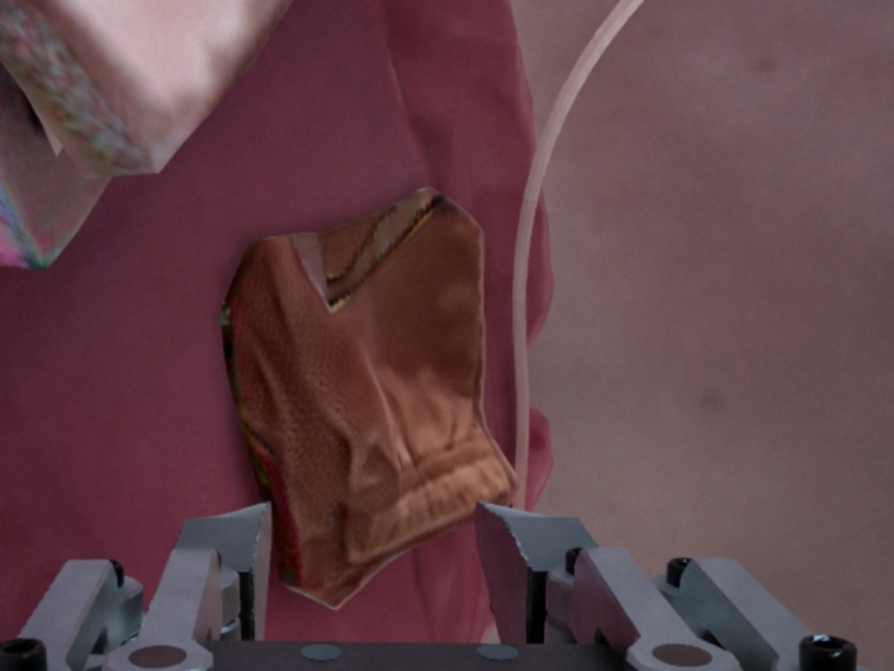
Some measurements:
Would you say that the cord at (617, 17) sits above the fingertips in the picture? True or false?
True.
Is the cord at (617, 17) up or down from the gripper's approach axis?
You'd move up.
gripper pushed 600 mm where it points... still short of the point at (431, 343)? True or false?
false
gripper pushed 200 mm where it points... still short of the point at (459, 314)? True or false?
true
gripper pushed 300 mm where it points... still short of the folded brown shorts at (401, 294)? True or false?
false
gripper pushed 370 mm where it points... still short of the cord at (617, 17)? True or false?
false
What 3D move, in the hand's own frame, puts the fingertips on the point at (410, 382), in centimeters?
You'd move 2.4 cm to the right, 1.6 cm down and 24.0 cm forward.
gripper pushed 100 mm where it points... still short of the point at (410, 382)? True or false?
true
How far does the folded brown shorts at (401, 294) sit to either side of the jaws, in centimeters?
Around 2.0 cm to the right.
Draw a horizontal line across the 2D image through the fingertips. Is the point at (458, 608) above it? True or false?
False.
